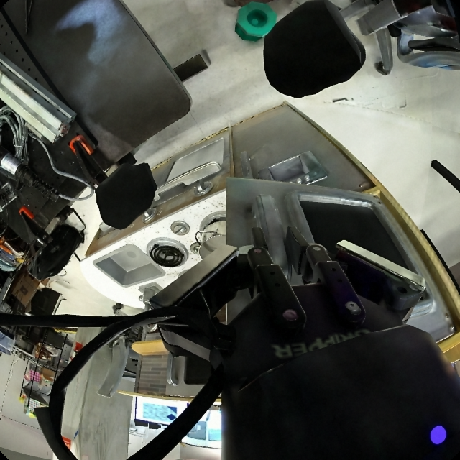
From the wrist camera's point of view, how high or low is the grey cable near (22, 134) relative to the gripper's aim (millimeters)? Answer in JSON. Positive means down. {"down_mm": -130}
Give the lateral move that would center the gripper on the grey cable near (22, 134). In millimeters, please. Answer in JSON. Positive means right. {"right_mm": -371}
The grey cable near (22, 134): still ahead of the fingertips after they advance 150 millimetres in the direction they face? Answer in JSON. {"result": false}
